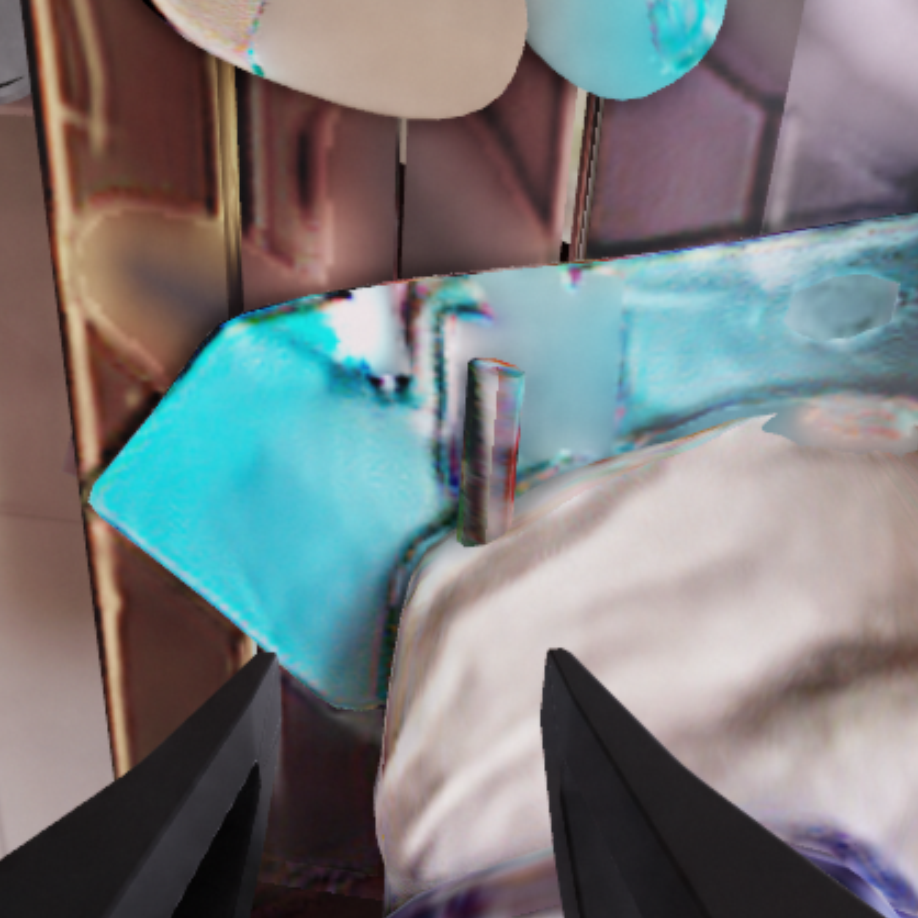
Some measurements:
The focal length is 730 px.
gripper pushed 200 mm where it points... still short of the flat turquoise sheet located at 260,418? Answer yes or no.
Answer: No.
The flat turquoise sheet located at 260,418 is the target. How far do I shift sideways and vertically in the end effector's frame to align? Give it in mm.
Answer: Left 53 mm / down 18 mm.
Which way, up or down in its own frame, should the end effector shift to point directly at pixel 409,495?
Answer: Down.
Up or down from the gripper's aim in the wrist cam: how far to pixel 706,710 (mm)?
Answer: Down 87 mm.
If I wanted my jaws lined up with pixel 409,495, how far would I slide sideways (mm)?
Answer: Left 3 mm.
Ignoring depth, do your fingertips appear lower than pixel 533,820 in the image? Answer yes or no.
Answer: No.
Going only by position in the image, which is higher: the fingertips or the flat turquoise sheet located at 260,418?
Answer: The flat turquoise sheet located at 260,418.
